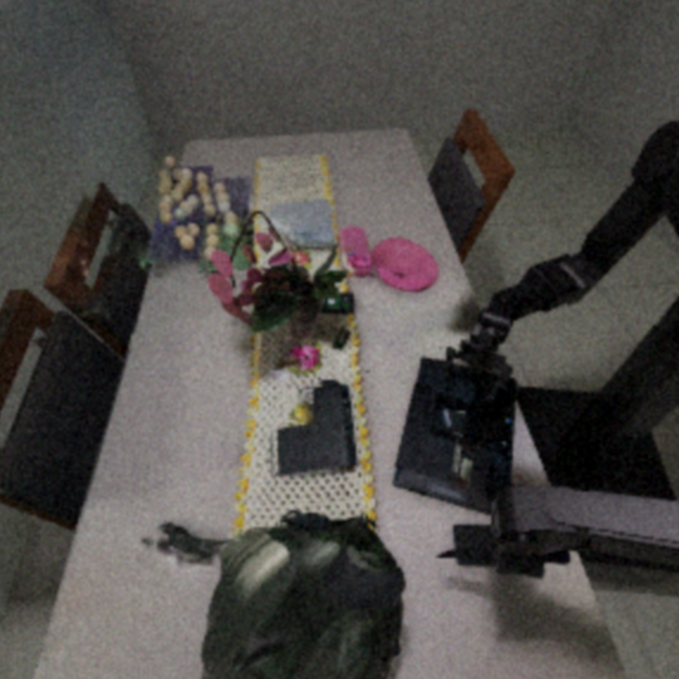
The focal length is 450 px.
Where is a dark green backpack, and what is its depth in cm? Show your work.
Location: (328, 594)
Edges: (202, 642), (398, 640)
Span in pixels = sqrt((398 - 202)^2 + (642 - 640)^2) = 196 px
Real span ≈ 30.4 cm
Distance = focal length * real span / span in pixels = 450 * 30.4 / 196 = 69.8 cm
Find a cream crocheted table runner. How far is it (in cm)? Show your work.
Location: (343, 492)
Edges: (249, 428), (365, 415)
Span in pixels = sqrt((365 - 249)^2 + (428 - 415)^2) = 117 px
Real span ≈ 27.8 cm
Distance = focal length * real span / span in pixels = 450 * 27.8 / 117 = 106.9 cm
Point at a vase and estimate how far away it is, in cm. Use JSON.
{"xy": [300, 295], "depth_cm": 109.9}
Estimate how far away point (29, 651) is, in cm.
142.8
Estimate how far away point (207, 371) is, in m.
1.190
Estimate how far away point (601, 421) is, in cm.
136.0
